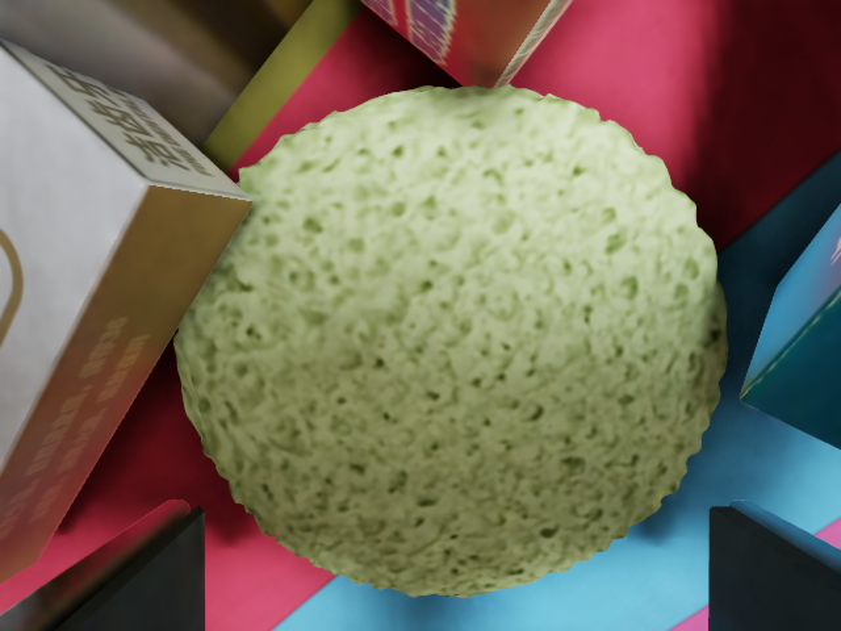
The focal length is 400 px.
[request] How far in front of the tool tip does the spot at pixel (603, 626) sit along the tool axis, ignoring sideways offset?
[reply] Estimated 28 millimeters.
[request] Operator question: is the spot at pixel (603, 626) on the right of the gripper? Write 1 for yes and 0 for no.
[reply] 1
[request] What's the sideways correction so the jaws line up with the spot at pixel (436, 580)?
[reply] 3 millimeters left, more or less.
[request] Would you say the spot at pixel (227, 530) is left or right of the gripper?
[reply] Confirmed: left.
